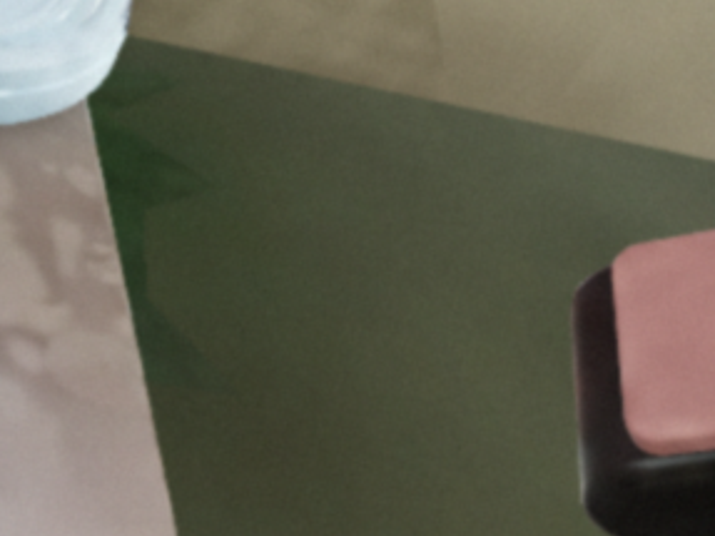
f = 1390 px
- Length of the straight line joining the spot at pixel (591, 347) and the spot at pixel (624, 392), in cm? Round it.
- 1 centimetre
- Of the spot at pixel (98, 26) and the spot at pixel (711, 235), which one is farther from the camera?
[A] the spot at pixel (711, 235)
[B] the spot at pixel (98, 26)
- B
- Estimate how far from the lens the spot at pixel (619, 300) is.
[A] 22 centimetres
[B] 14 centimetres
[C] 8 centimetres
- B
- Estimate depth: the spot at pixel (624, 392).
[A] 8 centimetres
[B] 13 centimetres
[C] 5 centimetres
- B
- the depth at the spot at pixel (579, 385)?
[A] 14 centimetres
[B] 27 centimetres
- A
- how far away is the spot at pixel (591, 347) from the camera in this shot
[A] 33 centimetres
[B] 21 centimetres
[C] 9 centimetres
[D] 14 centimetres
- D
